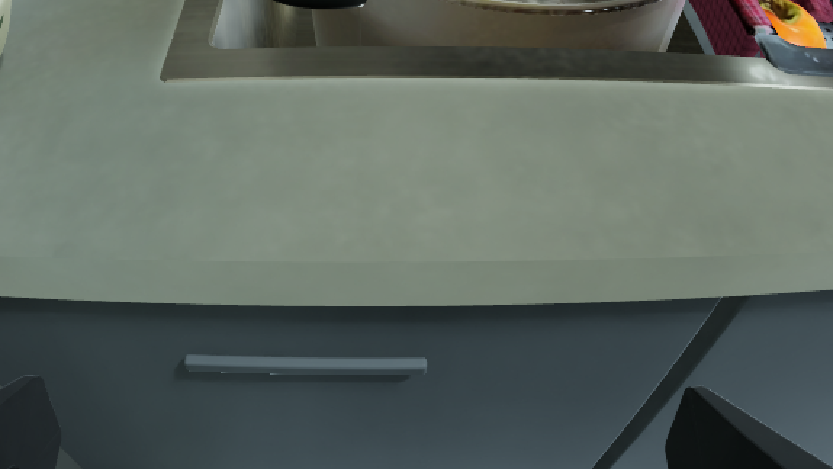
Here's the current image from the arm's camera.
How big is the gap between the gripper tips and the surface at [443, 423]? About 36.7 cm.
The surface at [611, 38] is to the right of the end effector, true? yes
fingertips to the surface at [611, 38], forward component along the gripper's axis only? 31.9 cm ahead.
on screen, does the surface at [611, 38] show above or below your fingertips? In the picture, the surface at [611, 38] is above the fingertips.
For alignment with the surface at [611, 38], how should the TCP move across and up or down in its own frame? You'd move 13.9 cm to the right and 2.7 cm down.
